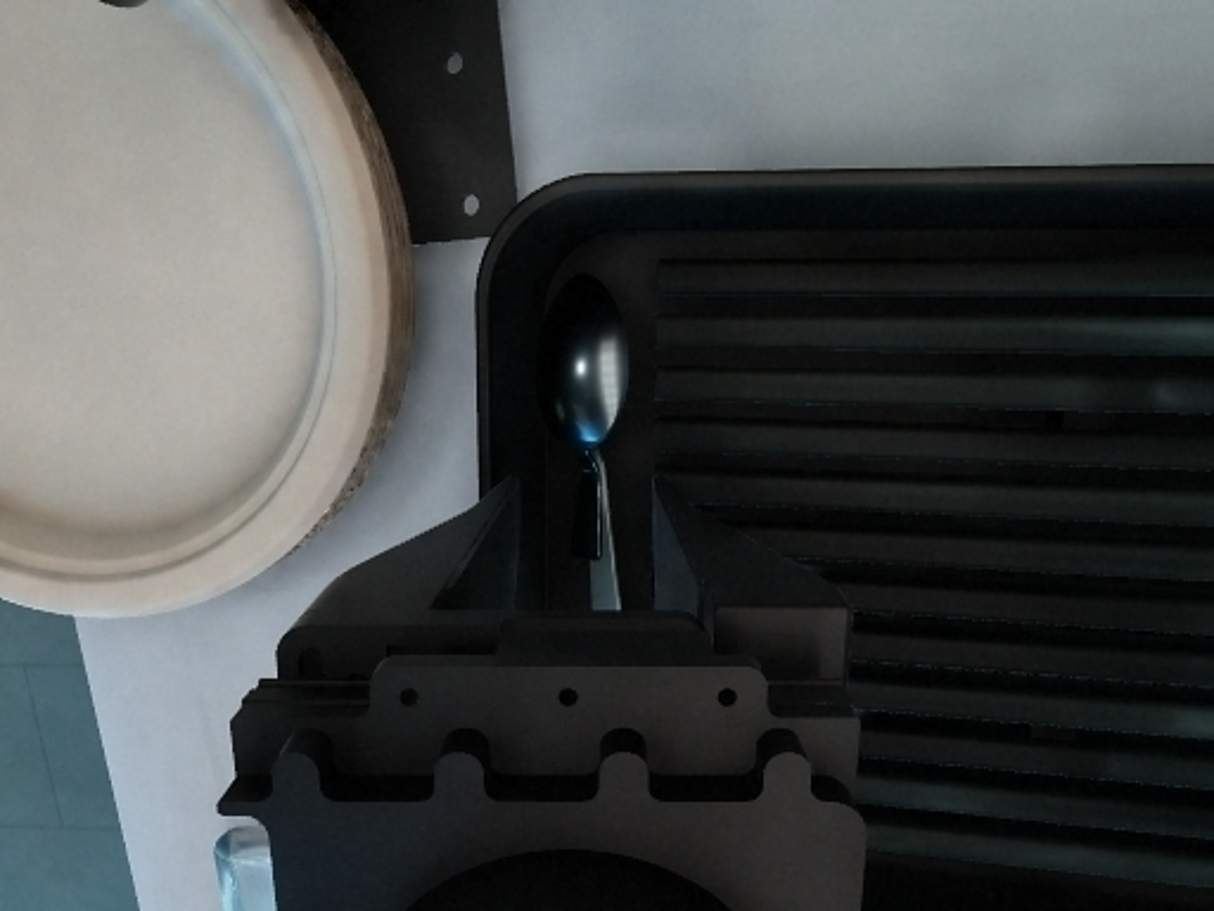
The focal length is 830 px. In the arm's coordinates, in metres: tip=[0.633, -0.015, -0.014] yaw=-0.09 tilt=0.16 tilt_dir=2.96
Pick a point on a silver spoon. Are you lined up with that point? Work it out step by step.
Silver spoon: pixel (579, 373)
Going straight down, the gripper lands at: (617, 457)
Error right in the image ≈ -0.007 m
Error up in the image ≈ 0.027 m
Image right, in the arm's axes = (cos(yaw), sin(yaw)) = (cos(-0.09), sin(-0.09)) = (0.996, -0.090)
Image up, in the arm's axes = (-sin(yaw), cos(yaw)) = (0.090, 0.996)
Move = error right · image right + error up · image up = -0.007 · (0.996, -0.090) + 0.027 · (0.090, 0.996) = (-0.005, 0.028) m
New position = tip + move = (0.633, -0.015) + (-0.005, 0.028) = (0.628, 0.013) m
Length of the move = √((-0.005)² + 0.028²) = 0.028 m
Lined up (within 0.02 m)? 0.028 ≥ 0.02, so no
